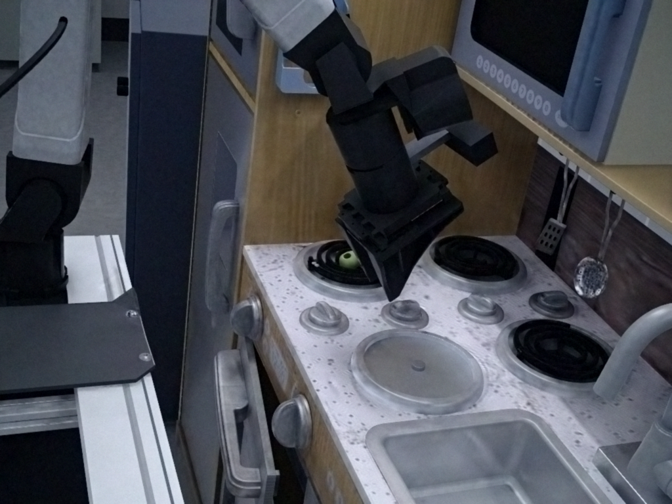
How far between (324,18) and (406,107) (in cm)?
10.6

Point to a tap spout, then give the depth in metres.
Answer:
[614, 375], 0.686 metres

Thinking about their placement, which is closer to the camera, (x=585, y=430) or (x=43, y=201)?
(x=43, y=201)

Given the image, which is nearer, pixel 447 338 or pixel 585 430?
pixel 585 430

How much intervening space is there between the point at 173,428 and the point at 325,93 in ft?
3.652

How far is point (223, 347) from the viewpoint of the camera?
122.7cm

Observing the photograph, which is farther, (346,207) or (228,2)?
(228,2)

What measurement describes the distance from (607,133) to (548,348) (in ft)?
0.894

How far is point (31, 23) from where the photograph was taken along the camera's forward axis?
2.313 feet

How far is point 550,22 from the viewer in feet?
2.859

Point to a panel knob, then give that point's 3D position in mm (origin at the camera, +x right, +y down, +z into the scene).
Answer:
(288, 413), at (-47, 161, 885)

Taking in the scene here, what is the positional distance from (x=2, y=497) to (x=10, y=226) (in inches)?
11.04

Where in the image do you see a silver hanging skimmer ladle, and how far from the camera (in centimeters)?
(594, 259), 97.0 centimeters

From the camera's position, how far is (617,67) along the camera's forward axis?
77.0 centimetres

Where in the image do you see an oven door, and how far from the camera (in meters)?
(251,479), 0.919 meters

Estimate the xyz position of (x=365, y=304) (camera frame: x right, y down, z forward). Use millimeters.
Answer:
(33, 60, 1005)

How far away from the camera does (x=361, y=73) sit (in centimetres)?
73.9

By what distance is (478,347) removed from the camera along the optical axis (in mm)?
958

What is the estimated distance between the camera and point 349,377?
878 mm

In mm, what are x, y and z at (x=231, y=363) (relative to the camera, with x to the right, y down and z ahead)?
(-128, 137, 1092)

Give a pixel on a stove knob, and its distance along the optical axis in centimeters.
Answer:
(483,309), 100.8 centimeters

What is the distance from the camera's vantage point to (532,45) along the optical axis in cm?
90.3
